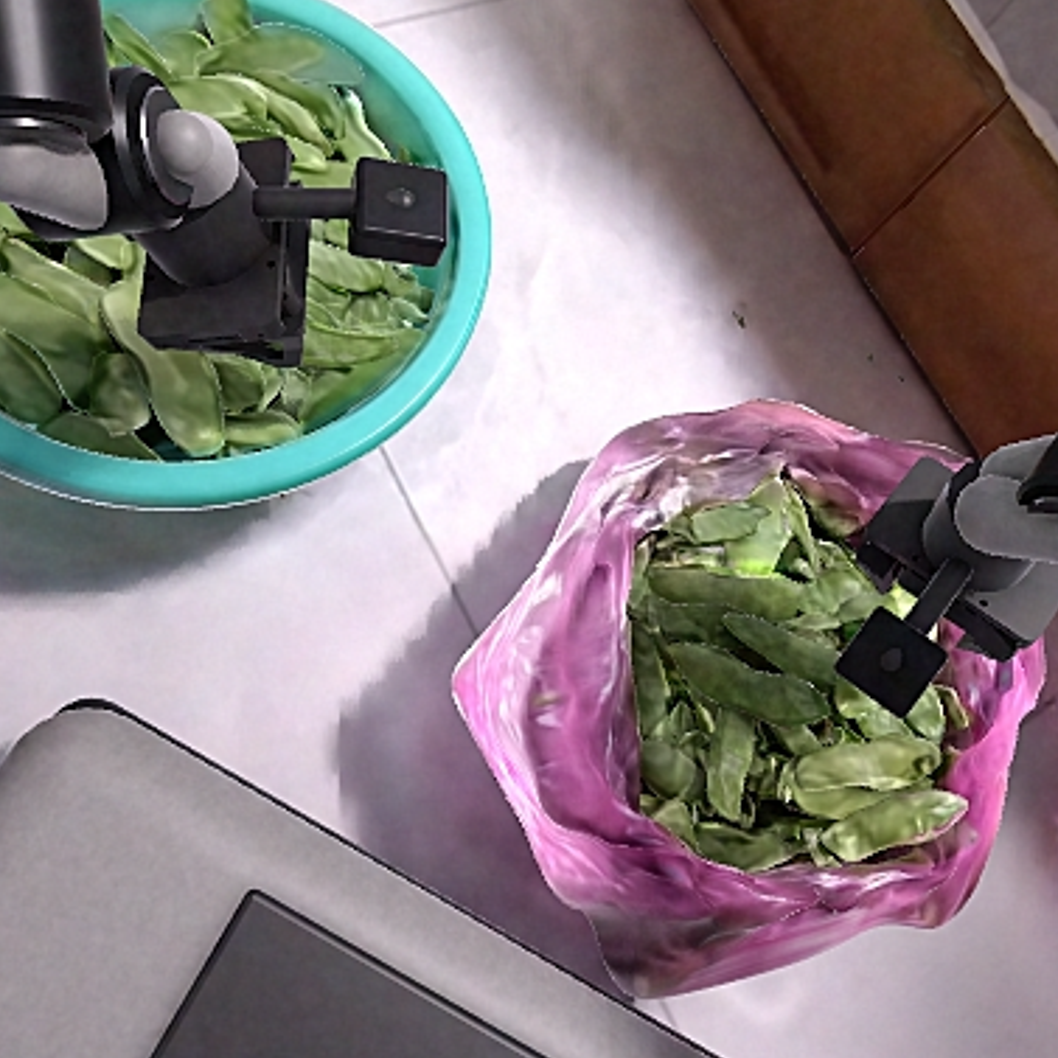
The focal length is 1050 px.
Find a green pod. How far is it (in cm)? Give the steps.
Pixel: (719, 672)
Edge pixels: (671, 655), (824, 718)
Apparent span = sqrt((824 - 671)**2 + (718 - 655)**2) = 165 px
Actual span ~ 10.5 cm
Distance = focal length * actual span / apparent span = 1050 * 10.5 / 165 = 66.8 cm
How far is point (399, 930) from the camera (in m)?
0.513
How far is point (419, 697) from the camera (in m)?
0.750
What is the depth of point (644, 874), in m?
0.600
